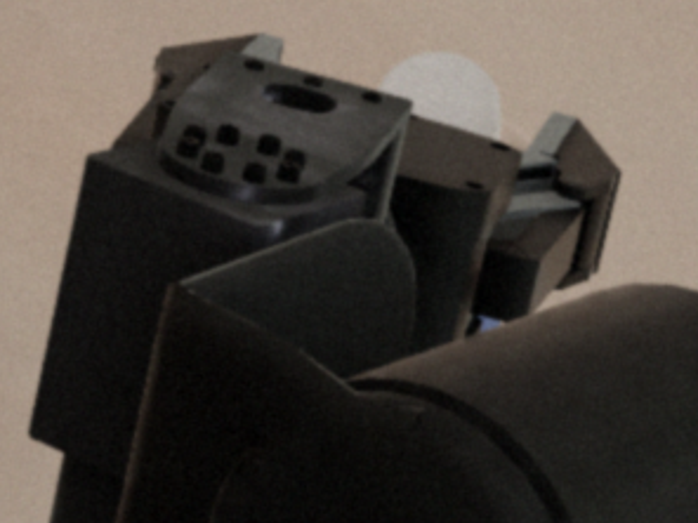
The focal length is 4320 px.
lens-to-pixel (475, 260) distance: 946 millimeters
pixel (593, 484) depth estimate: 758 millimeters
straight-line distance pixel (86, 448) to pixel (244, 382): 91 millimeters
